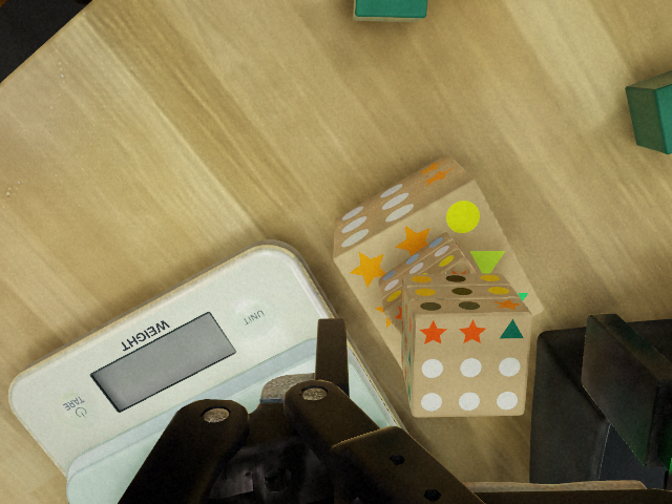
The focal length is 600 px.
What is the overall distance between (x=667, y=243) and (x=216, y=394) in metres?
0.208

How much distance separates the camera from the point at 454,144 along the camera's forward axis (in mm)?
253

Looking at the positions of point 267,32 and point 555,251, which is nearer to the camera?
point 267,32

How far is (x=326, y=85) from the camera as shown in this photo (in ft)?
0.808

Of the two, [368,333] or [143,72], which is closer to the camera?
[143,72]

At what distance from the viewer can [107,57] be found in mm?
244

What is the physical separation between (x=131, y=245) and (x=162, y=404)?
0.238 ft

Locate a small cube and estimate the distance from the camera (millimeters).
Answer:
[448,371], 157 millimeters

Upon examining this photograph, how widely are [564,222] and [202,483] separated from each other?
0.697ft

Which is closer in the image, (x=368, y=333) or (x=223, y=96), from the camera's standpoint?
(x=223, y=96)

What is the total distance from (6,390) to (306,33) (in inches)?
8.58

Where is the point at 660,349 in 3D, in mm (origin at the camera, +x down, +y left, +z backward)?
(40, -134, -249)

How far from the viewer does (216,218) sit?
264mm

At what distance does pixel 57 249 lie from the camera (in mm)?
269

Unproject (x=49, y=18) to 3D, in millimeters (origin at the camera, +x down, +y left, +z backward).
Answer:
(-353, 433, -915)

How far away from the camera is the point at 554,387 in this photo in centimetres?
25.5

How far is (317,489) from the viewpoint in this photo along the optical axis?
4.73 inches

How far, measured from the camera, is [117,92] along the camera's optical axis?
0.248 m
